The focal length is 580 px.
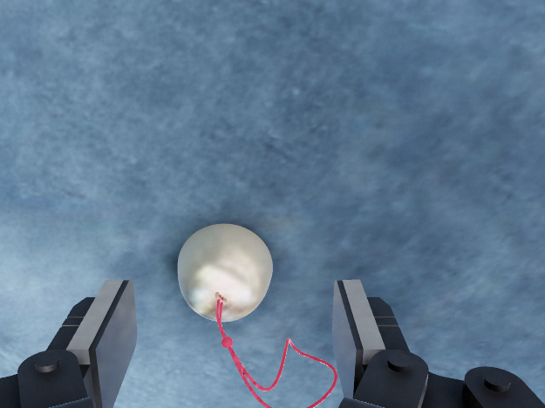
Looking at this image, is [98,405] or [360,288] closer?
[98,405]

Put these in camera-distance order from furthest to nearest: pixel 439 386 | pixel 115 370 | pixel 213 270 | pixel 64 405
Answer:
pixel 213 270, pixel 115 370, pixel 439 386, pixel 64 405

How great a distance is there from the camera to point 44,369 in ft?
0.385

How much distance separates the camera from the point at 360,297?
151mm

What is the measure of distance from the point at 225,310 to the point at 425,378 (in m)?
0.071

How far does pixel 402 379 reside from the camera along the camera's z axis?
117 mm

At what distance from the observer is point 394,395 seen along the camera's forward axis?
0.368 feet

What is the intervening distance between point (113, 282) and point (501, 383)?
10.0cm

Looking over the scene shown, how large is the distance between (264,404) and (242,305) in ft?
0.105

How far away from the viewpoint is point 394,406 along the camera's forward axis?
109 mm

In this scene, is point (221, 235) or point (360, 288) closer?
point (360, 288)

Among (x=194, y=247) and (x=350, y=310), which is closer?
(x=350, y=310)

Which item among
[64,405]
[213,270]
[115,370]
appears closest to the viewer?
[64,405]

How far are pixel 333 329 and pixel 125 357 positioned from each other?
0.193 ft

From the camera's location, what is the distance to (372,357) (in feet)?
0.407

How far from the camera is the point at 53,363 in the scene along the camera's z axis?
11.8 centimetres

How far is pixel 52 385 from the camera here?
11.4cm

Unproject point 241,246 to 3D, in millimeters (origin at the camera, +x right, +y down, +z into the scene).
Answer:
(-9, 13, 174)

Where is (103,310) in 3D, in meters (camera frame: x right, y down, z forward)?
(-0.042, 0.027, 0.143)

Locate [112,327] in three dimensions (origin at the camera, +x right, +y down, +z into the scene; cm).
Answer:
(-4.0, 3.1, 14.1)

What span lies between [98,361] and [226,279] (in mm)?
48

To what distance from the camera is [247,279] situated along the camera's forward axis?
0.559 ft
